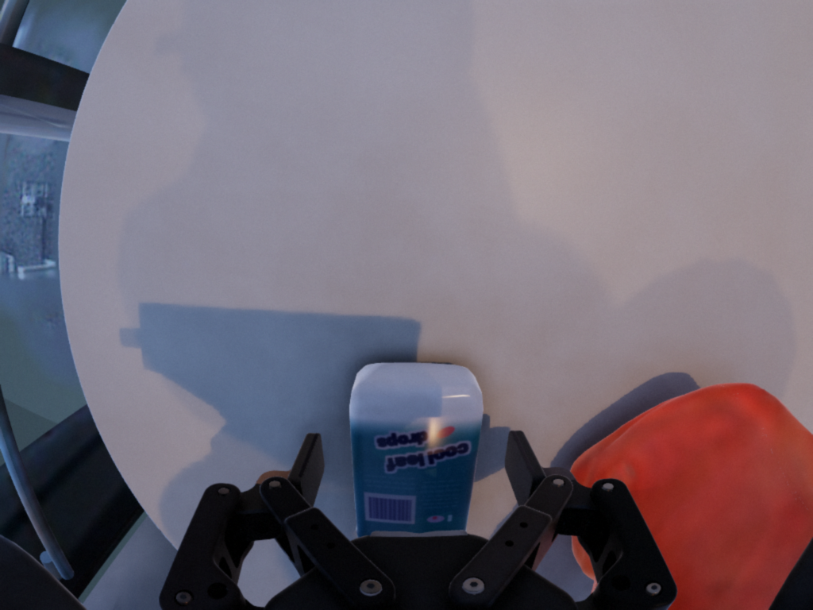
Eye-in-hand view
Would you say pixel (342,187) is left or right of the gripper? left
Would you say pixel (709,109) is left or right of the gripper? right
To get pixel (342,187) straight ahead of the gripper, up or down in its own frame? up
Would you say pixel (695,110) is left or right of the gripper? right
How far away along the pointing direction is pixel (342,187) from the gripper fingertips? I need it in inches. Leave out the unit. 0.6
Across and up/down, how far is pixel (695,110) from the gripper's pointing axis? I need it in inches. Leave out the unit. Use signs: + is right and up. 6.4, 7.0
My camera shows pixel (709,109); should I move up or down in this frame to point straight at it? up
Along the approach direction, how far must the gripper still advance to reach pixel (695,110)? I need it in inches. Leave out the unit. 0.6
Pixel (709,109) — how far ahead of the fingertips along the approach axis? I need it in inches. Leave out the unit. 0.6
